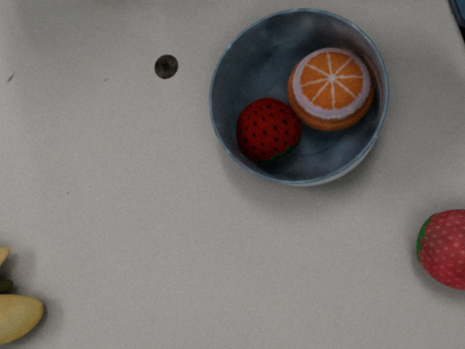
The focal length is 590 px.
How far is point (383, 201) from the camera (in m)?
0.400
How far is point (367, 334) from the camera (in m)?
0.392
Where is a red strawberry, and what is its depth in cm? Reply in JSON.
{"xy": [454, 245], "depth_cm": 34.3}
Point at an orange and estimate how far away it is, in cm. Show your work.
Location: (320, 81)
Endpoints: (297, 115), (364, 63)
Apparent size = √((364 - 297)² + (115 - 63)²) = 85 px
Physical size ≈ 5.5 cm
Depth = focal length · physical size / apparent size = 590 · 5.5 / 85 = 38.2 cm
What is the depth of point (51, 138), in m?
0.478
